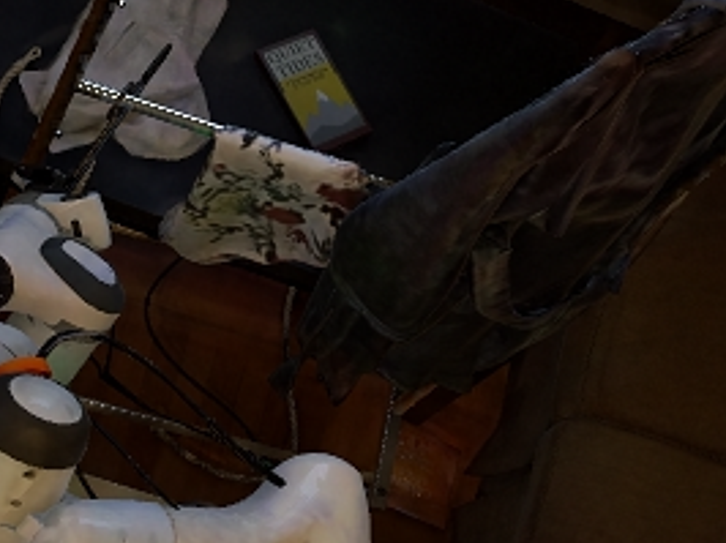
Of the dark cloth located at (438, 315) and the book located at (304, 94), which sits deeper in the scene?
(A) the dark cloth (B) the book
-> B
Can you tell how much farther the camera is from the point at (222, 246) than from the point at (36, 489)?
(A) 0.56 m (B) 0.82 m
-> B
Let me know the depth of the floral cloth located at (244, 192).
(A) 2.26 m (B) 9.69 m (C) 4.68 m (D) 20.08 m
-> A
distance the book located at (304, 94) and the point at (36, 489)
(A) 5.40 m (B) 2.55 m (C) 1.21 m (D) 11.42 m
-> C
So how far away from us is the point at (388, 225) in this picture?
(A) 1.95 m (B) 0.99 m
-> A
